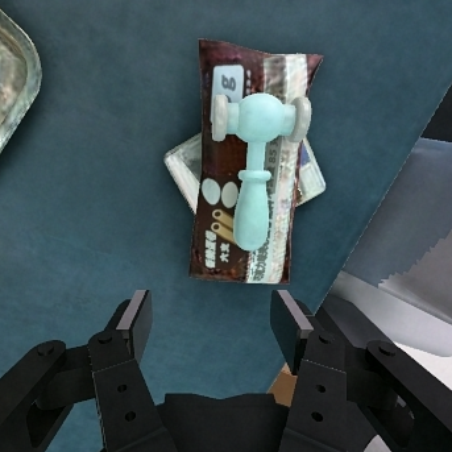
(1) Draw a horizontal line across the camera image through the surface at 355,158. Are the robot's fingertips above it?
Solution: No.
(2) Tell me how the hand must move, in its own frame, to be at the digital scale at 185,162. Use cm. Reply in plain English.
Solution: To get to the digital scale at 185,162: 2.0 centimeters left, 7.4 centimeters up and 13.1 centimeters forward.
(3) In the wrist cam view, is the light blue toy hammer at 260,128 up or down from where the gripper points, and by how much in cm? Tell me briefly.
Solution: Offset is 9.8 centimeters up.
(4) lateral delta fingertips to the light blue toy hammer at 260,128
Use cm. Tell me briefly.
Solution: Approximately 3.8 centimeters right.
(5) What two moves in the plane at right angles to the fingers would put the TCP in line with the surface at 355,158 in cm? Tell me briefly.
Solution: The move is 14.5 centimeters right and 7.8 centimeters up.
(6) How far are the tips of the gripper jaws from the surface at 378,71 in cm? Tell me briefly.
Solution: Close to 26.1 centimeters.
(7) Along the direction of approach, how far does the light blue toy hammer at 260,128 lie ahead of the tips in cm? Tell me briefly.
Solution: 8.3 centimeters ahead.
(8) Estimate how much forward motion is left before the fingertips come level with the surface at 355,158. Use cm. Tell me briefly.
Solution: 14.4 centimeters ahead.
